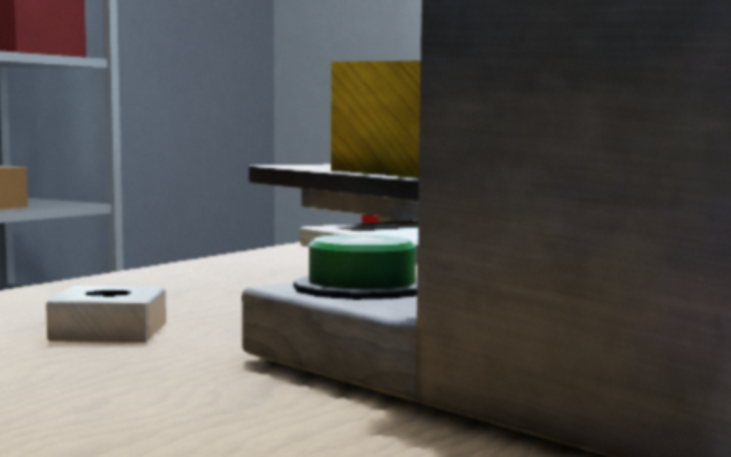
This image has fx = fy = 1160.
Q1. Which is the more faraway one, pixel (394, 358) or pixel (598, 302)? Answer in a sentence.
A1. Between pixel (394, 358) and pixel (598, 302), the one lying at greater depth is pixel (394, 358).

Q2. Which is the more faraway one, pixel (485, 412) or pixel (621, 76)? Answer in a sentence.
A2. Between pixel (485, 412) and pixel (621, 76), the one lying at greater depth is pixel (485, 412).

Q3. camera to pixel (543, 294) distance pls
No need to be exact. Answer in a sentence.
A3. The scene depth at pixel (543, 294) is 22 cm.

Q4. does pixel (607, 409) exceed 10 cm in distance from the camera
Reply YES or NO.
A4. YES.

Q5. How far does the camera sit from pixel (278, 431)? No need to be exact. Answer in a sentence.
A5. Along the camera's viewing axis, pixel (278, 431) is 24 cm out.

